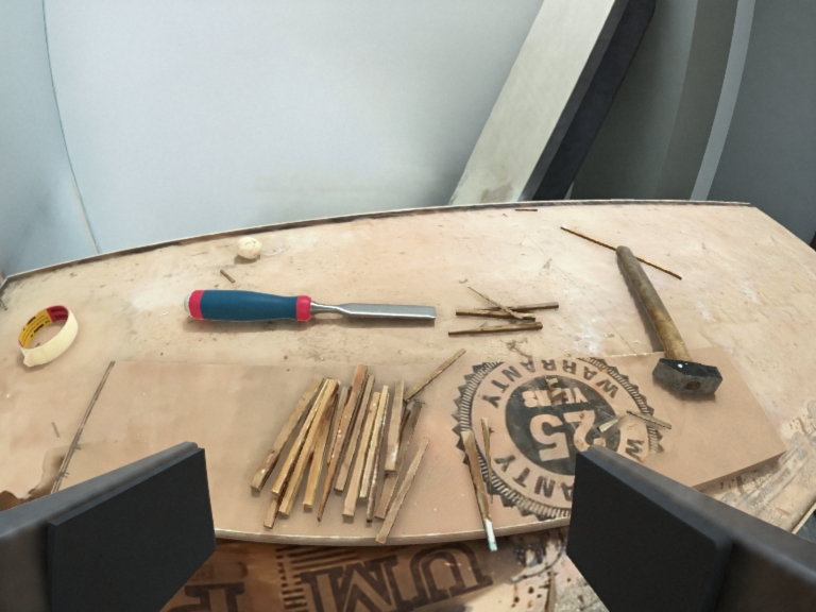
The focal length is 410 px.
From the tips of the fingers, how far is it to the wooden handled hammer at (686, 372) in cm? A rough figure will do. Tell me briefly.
Approximately 36 cm.
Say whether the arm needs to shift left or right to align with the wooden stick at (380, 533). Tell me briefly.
I'm going with left.
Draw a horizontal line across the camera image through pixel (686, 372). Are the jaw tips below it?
Yes.
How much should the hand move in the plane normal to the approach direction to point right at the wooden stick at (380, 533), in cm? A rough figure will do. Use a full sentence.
Move the gripper 1 cm to the left and 9 cm down.
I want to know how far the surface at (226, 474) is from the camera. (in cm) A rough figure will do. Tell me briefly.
I'd estimate 26 cm.
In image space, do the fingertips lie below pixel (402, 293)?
Yes.
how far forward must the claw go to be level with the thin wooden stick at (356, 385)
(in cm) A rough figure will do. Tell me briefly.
Estimated 25 cm.
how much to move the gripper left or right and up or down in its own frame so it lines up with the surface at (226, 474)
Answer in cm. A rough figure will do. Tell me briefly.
Go 13 cm to the left and 6 cm down.
